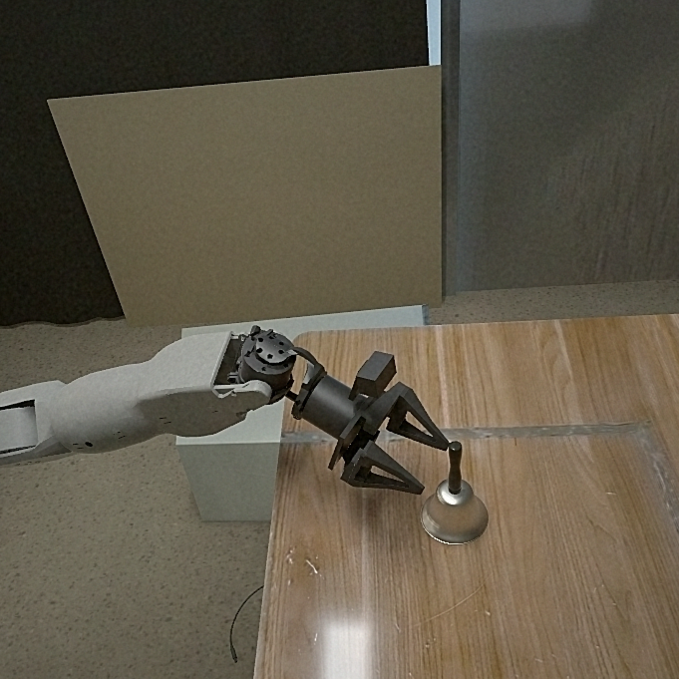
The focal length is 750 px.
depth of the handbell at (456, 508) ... 0.83 m
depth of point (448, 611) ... 0.78 m
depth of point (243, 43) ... 2.00 m
